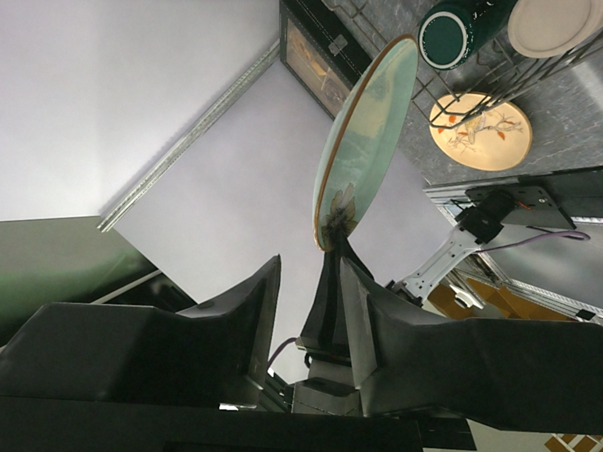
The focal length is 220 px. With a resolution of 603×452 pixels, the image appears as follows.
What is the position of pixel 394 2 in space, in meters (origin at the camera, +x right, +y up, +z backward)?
(0.173, 0.416, -0.406)

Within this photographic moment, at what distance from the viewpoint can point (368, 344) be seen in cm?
8.2

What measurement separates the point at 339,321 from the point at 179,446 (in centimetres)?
20.3

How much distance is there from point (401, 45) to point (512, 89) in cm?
28.1

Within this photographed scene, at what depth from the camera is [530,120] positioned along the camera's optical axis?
1.255 ft

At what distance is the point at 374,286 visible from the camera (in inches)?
3.76

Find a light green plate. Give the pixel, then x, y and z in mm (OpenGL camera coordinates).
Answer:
(382, 99), at (78, 122, -211)

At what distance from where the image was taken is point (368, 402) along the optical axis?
0.091 m

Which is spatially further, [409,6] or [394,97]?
[409,6]

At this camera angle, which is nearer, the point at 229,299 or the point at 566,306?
the point at 229,299

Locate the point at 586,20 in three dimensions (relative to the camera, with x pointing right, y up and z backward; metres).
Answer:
(0.216, 0.156, -0.166)

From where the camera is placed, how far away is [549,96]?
1.113 feet

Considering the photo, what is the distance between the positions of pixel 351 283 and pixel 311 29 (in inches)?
25.61

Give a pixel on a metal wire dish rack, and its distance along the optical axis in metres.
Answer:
(579, 55), 0.222 metres

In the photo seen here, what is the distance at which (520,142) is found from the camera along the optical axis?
0.407 meters

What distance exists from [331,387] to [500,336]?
17.8 cm

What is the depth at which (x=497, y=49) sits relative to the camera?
344mm

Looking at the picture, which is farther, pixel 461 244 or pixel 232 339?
pixel 461 244

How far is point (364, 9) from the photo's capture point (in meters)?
0.464
